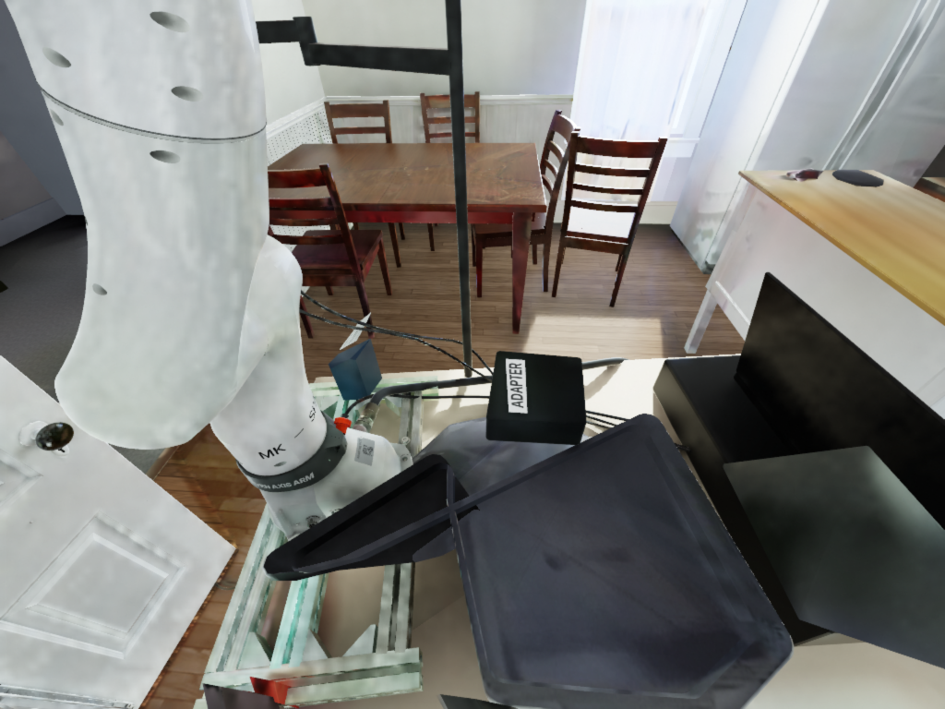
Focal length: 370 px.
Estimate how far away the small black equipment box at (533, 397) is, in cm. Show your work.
Physical size ≈ 12.7 cm
Endpoints: (489, 395), (584, 400)
Apparent size = sqrt((584 - 489)^2 + (400 - 395)^2) = 95 px
Depth = focal length * physical size / apparent size = 370 * 12.7 / 95 = 49.5 cm
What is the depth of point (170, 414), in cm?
27.6
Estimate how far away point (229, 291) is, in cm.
28.4
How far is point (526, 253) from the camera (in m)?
1.814
